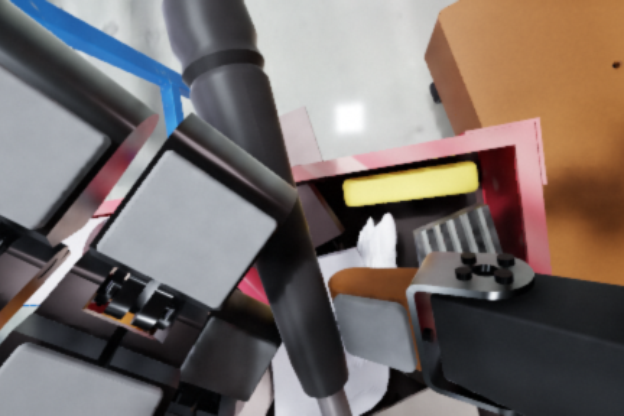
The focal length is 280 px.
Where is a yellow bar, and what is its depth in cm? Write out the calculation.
Pixel: (426, 188)
Edge pixels: (344, 192), (477, 175)
Size in the image = √((477 - 344)² + (192 - 175)²) = 134 px
Physical size ≈ 7.1 cm
Depth = focal length × physical size / size in the image = 280 × 7.1 / 134 = 14.8 cm
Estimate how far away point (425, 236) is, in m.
0.146
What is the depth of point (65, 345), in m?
0.051
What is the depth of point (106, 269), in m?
0.062
